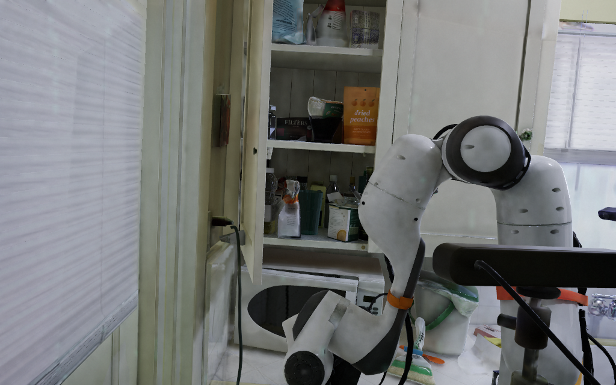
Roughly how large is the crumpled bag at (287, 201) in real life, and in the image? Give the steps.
Physical size ~ 18.9 cm
Opposite edges: (287, 180), (287, 238)
Apparent size = 238 - 180 = 58 px
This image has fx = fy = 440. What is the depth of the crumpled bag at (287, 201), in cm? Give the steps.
Depth = focal length * physical size / apparent size = 440 * 18.9 / 58 = 143.4 cm
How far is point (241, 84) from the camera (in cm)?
130.3
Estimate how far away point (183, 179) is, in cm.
98.8
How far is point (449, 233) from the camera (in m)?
1.32
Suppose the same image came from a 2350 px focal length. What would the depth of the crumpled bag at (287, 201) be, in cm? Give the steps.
Depth = focal length * physical size / apparent size = 2350 * 18.9 / 58 = 765.8 cm
